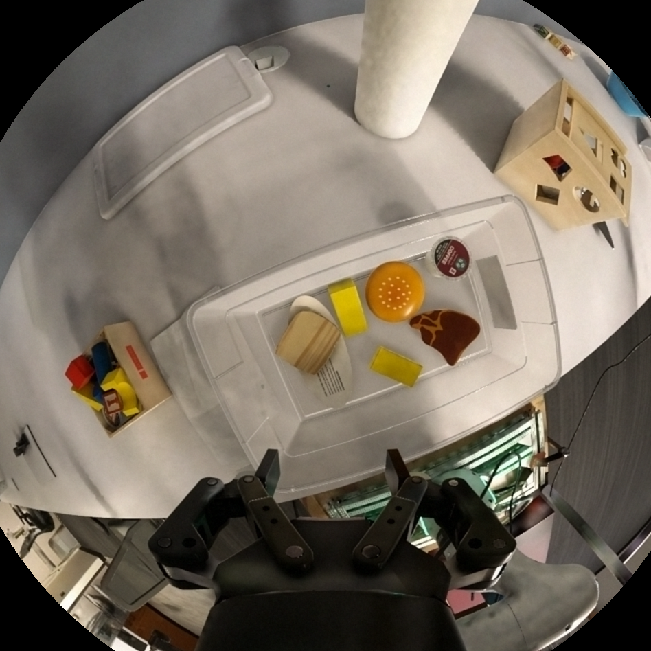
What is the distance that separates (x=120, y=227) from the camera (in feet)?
1.043

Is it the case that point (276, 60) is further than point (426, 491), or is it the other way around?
point (276, 60)

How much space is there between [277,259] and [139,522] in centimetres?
156.8

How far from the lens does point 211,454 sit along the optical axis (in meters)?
0.352

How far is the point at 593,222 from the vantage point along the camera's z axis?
0.199 m

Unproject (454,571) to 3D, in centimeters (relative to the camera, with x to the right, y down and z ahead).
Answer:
(4.6, 8.9, 5.8)

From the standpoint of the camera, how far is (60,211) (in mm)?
320

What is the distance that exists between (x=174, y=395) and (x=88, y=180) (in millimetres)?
450

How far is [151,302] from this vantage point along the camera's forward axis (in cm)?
32.9

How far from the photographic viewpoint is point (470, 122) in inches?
10.72

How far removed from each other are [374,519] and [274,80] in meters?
0.833

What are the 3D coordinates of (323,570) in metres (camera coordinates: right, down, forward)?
(-0.001, 0.082, 0.062)

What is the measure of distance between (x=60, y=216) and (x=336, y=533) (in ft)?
2.242

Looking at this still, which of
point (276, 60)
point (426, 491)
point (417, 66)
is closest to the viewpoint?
point (426, 491)

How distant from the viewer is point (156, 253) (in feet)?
1.050

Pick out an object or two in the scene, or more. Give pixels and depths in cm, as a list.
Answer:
- yellow arch block (133, 402): 28.6 cm
- wooden shape sorter box (524, 156): 20.8 cm
- wooden crate (134, 365): 30.0 cm
- plastic bin lid (118, 178): 29.8 cm
- white paper towel roll (408, 73): 15.9 cm
- wooden toy bread slice (294, 347): 30.9 cm

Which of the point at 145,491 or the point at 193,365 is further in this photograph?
the point at 145,491

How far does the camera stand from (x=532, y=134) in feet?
0.616
